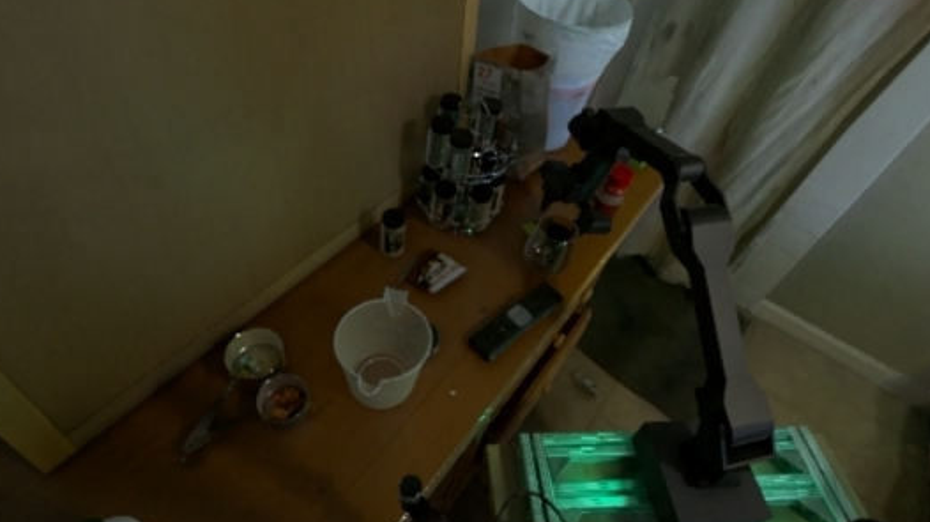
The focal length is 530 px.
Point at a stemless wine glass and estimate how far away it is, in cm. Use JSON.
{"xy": [557, 262], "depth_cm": 94.5}
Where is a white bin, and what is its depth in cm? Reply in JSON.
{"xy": [586, 32], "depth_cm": 100.7}
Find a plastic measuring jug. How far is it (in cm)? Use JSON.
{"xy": [398, 347], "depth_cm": 84.6}
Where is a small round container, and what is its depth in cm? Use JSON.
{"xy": [292, 381], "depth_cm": 79.2}
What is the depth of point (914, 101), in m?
1.447
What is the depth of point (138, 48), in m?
0.536
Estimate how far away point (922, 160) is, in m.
1.520
